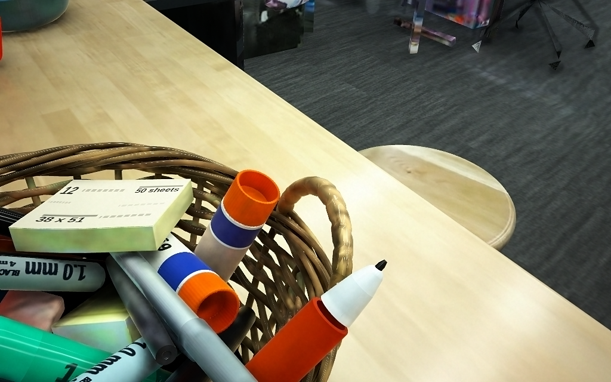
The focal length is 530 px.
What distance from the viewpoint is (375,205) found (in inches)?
15.51

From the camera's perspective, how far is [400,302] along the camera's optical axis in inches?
12.51

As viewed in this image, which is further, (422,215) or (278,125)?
(278,125)

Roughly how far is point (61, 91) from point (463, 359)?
44.0 centimetres

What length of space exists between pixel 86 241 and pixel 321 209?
8.86 inches

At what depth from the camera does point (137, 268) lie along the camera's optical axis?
173mm

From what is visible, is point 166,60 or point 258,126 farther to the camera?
point 166,60

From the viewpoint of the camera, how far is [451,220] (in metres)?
0.383

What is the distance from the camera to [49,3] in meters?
0.636

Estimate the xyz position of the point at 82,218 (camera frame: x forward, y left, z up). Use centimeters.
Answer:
(18.5, 7.8, -1.0)

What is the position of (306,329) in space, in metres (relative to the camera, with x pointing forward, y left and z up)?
(0.132, 0.000, -0.034)

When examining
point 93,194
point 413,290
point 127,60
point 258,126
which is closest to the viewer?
point 93,194

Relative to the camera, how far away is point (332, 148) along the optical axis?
0.454 metres

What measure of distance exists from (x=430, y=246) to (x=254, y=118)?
0.214 m

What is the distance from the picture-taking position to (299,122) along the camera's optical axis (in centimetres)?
48.9

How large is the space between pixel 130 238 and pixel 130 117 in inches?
13.09

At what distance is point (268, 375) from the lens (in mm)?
134
